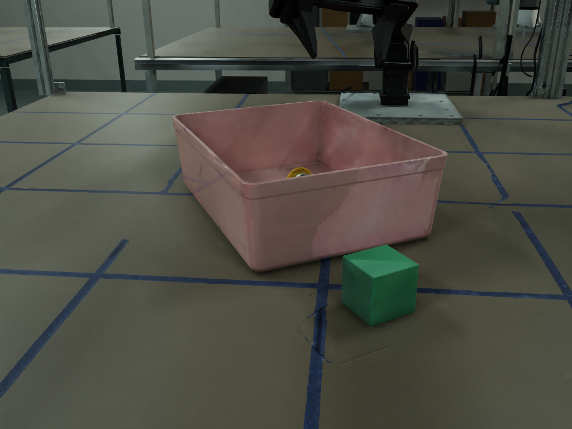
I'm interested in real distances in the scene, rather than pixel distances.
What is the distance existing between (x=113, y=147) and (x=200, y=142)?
41.6cm

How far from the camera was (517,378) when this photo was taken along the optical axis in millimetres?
450

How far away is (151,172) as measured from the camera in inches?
36.00

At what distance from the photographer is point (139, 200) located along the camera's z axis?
2.639 ft

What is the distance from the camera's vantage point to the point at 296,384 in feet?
1.466

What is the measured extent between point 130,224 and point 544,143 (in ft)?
2.429

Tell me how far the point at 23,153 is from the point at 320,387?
0.790m

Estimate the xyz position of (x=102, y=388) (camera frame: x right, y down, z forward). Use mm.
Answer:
(-140, 132, 444)

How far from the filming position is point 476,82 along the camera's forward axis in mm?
2020

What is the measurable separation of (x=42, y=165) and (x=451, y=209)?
25.46 inches

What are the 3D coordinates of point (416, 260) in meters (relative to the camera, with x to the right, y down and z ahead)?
(0.141, 0.050, 0.632)

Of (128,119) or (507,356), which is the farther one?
(128,119)

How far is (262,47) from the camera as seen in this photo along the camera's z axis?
235.7 centimetres

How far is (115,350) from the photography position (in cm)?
48.9

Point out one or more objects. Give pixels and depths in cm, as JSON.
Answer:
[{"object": "pink bin", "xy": [250, 168], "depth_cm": 89.3}, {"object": "green cube", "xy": [390, 285], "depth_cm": 51.0}]

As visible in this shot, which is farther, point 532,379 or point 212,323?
point 212,323

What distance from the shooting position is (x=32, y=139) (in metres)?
1.100

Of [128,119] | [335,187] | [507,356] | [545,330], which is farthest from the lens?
[128,119]
